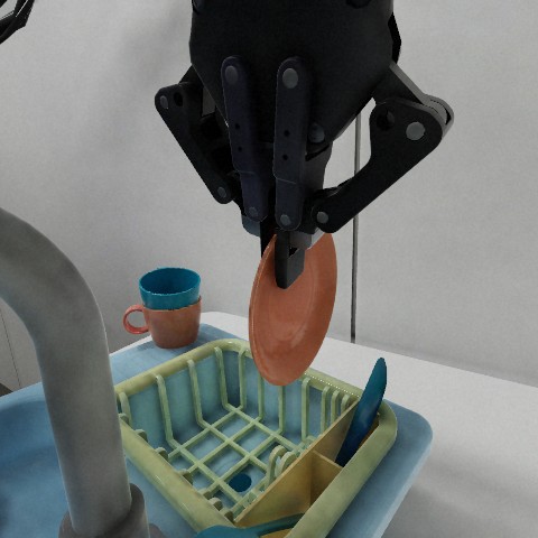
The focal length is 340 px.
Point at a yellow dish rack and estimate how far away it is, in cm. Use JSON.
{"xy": [284, 489], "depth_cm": 18.4}
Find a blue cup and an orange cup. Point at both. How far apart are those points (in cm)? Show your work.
Blue cup: pixel (178, 281), depth ≈ 36.2 cm
Orange cup: pixel (166, 326), depth ≈ 31.9 cm
Difference in the image plane ≈ 4.0 cm
Depth difference = 36.2 − 31.9 = 4.3 cm
Distance = √(difference in the image plane² + depth difference²) = √(4.0² + 4.3²) = 5.9 cm
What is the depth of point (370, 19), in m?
0.103
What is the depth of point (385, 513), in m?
0.174
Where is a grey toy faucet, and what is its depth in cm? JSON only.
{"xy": [80, 404], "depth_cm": 9.4}
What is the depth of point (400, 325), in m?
0.506
